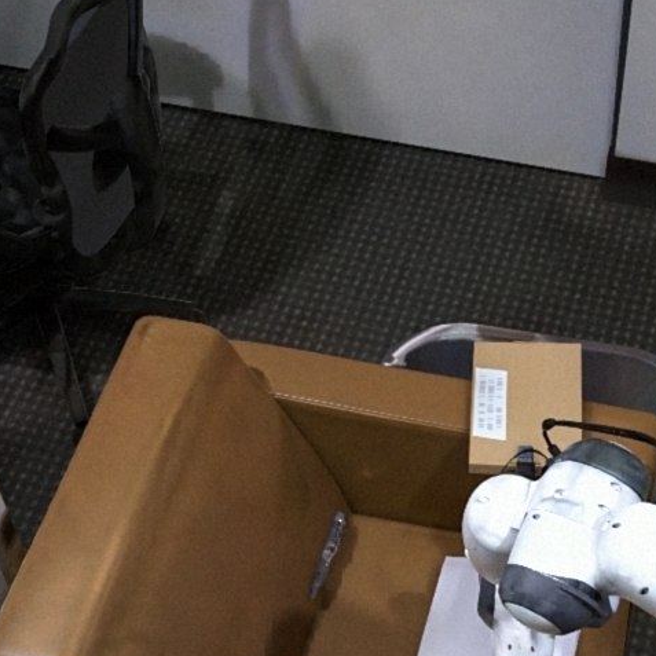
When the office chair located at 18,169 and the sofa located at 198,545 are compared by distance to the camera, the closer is the sofa.
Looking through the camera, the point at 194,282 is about 3.57 meters away.
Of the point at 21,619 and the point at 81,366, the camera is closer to the point at 21,619.
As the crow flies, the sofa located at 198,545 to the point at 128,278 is 1.47 meters.
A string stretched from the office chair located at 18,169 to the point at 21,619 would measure 1.34 meters.
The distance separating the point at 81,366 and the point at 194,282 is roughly 0.33 meters.
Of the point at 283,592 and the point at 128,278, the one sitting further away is the point at 128,278.
